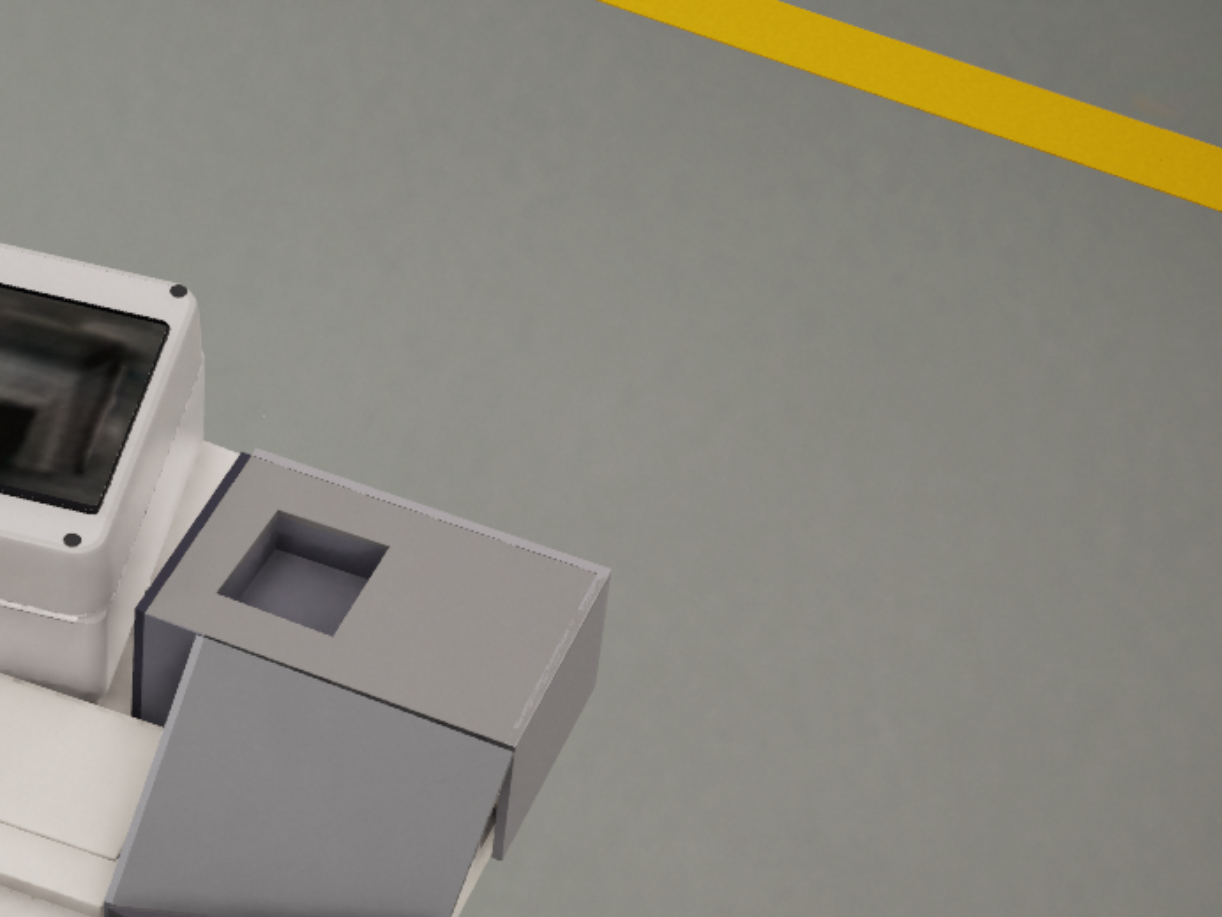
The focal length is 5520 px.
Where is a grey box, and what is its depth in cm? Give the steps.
Location: (355, 732)
Endpoints: (134, 652), (524, 818)
Apparent size = √((524 - 134)² + (818 - 652)²) = 424 px
Physical size ≈ 15.2 cm
Depth = focal length × physical size / apparent size = 5520 × 15.2 / 424 = 197.9 cm
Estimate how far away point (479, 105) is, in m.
3.235
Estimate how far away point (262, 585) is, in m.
2.004
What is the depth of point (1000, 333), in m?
3.137
